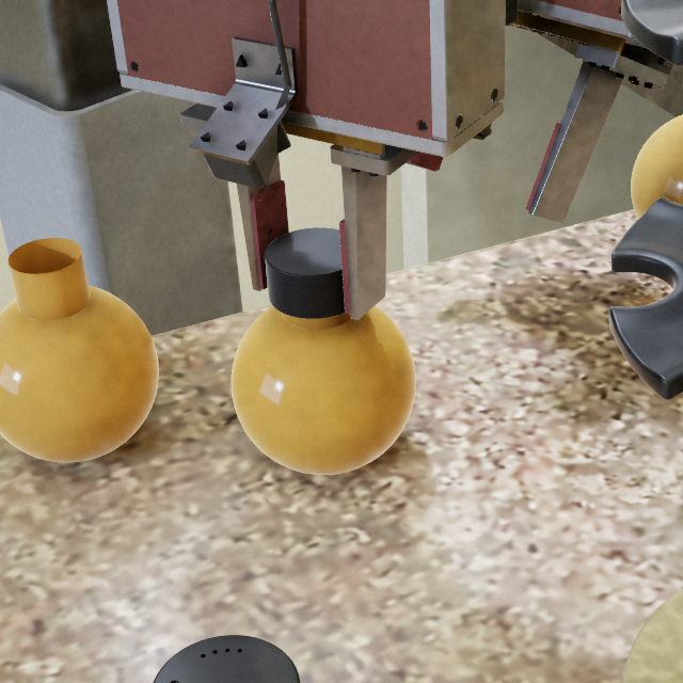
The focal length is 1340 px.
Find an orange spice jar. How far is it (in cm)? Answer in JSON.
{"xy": [292, 383], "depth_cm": 55.5}
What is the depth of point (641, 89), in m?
1.187
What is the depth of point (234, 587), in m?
0.540
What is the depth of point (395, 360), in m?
0.569
